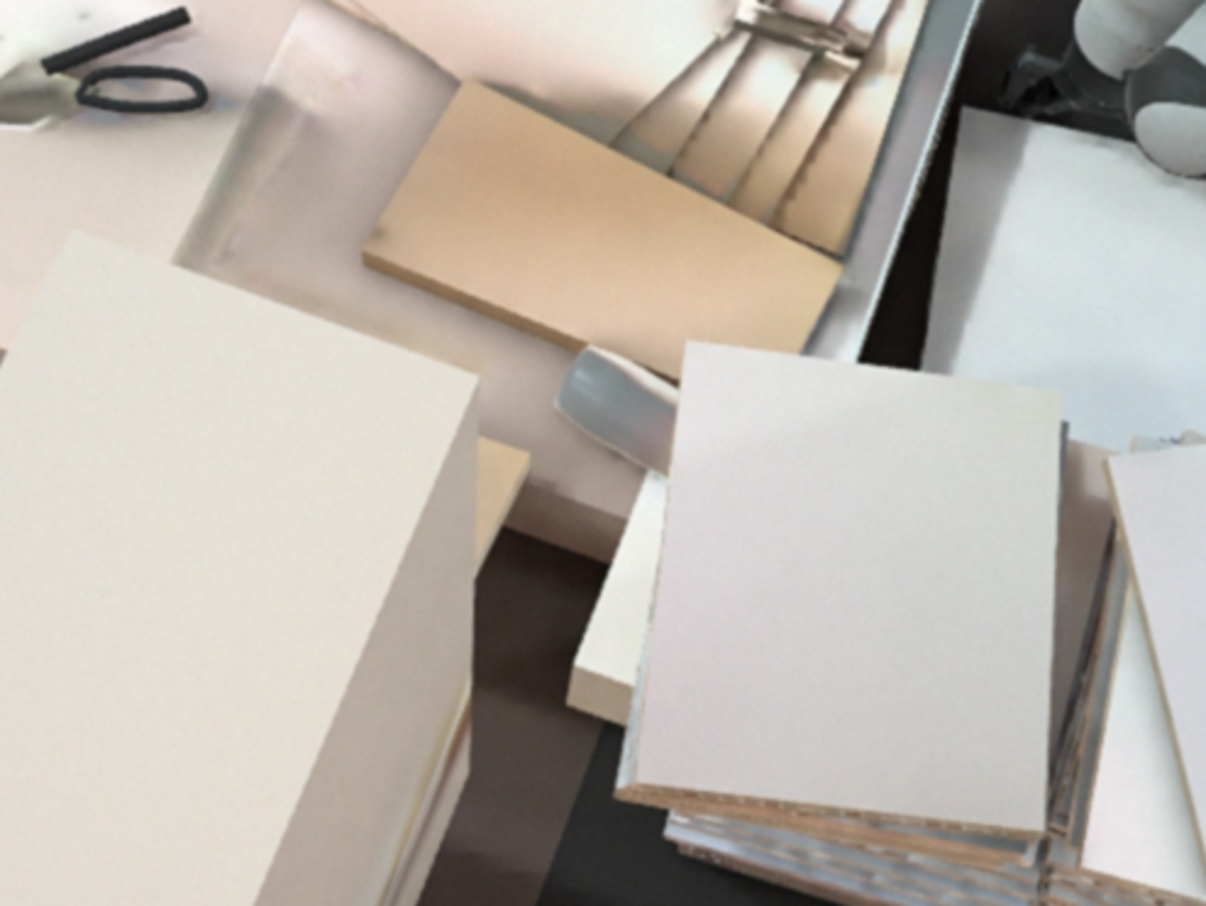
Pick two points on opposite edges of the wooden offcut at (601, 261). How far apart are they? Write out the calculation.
True size ≈ 15.1 cm
Opposite edges: (559, 346), (648, 168)
Size in the image = sqrt((648 - 559)^2 + (346 - 168)^2) = 199 px
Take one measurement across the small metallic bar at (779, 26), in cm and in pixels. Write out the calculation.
True size ≈ 10.6 cm
Opposite edges: (730, 13), (865, 51)
Size in the image = sqrt((865 - 730)^2 + (51 - 13)^2) = 140 px
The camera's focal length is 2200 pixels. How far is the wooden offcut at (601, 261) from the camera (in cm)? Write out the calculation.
Distance = focal length * true size / size in the image = 2200 * 15.1 / 199 = 166.9 cm
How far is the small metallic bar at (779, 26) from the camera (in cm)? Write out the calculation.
Distance = focal length * true size / size in the image = 2200 * 10.6 / 140 = 166.6 cm
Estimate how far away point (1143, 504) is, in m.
1.376
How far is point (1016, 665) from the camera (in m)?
1.296
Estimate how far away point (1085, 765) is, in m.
1.346
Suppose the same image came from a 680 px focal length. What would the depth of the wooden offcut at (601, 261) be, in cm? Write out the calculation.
Distance = focal length * true size / size in the image = 680 * 15.1 / 199 = 51.6 cm
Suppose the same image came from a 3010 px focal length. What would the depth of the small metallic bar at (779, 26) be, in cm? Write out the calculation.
Distance = focal length * true size / size in the image = 3010 * 10.6 / 140 = 227.9 cm
